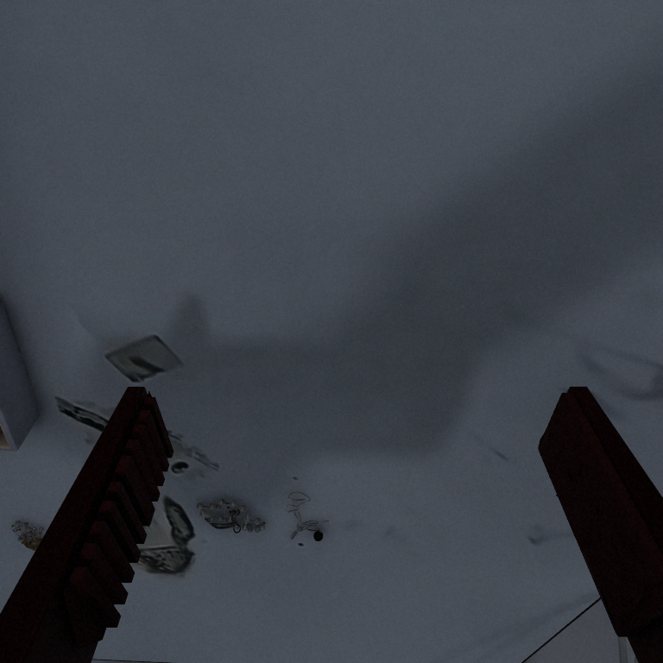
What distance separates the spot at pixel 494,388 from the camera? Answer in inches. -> 9
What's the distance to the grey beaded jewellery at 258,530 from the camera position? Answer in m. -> 0.31
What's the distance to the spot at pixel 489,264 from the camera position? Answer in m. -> 0.19
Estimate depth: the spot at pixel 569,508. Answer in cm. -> 10
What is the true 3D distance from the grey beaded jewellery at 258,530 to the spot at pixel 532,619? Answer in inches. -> 11
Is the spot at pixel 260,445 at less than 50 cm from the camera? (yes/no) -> yes
